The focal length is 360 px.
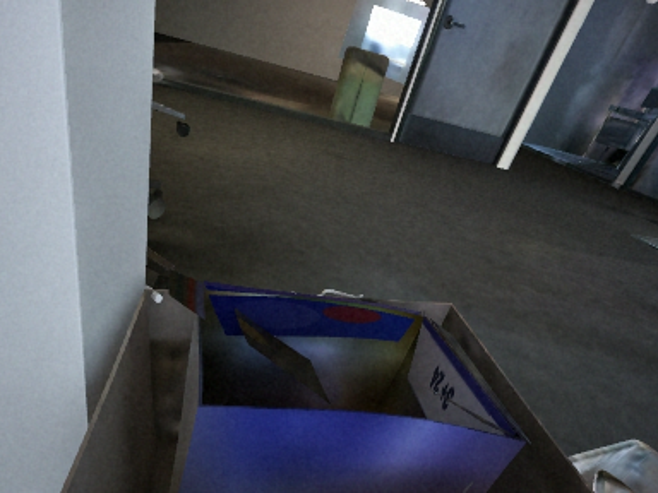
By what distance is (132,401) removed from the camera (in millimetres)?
322

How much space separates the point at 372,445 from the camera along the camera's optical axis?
26.4 centimetres

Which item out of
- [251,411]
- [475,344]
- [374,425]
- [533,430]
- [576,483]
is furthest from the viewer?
[475,344]

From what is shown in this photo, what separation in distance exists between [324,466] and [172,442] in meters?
0.304

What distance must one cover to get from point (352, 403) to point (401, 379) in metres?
0.078

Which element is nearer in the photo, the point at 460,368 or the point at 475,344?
the point at 460,368

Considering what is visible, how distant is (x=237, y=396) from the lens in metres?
0.440

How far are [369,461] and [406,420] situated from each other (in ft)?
0.160

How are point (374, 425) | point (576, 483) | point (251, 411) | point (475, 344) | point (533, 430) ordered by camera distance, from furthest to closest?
point (475, 344), point (533, 430), point (576, 483), point (374, 425), point (251, 411)

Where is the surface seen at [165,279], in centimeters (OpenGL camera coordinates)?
(-30.4, -6.7, -65.3)

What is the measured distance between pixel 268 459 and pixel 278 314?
14.9 cm

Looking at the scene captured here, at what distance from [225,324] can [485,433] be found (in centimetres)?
23.9

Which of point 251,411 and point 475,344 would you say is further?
point 475,344

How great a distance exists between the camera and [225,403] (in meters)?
0.442

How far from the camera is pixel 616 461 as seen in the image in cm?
48.3

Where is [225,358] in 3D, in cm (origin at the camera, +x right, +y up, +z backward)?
(-12.0, -13.2, -40.9)

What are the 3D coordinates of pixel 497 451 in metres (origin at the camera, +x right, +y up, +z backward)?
(0.128, -0.158, -0.282)

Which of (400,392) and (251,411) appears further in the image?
(400,392)

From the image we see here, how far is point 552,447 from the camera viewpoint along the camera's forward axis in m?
0.309

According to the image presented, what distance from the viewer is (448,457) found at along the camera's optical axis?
0.922 feet

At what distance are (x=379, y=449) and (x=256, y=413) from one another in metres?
0.102

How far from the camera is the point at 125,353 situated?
288 mm

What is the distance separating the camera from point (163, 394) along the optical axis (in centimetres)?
42.2
